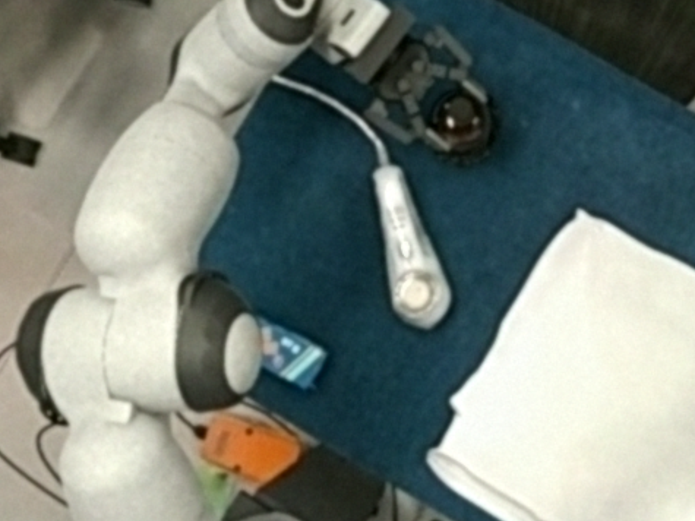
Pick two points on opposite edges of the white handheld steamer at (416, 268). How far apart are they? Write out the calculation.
Real size ≈ 20.4 cm
Edges: (400, 169), (426, 328)
Size in pixels = √((426 - 400)² + (328 - 169)²) = 161 px
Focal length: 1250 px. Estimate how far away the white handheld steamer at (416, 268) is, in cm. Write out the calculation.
Distance from the camera = focal length · real size / size in pixels = 1250 · 20.4 / 161 = 158.4 cm
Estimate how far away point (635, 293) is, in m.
1.58
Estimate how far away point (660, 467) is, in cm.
156.3
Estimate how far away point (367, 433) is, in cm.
158.1
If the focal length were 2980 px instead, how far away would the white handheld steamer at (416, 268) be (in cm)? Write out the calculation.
Distance from the camera = focal length · real size / size in pixels = 2980 · 20.4 / 161 = 377.6 cm
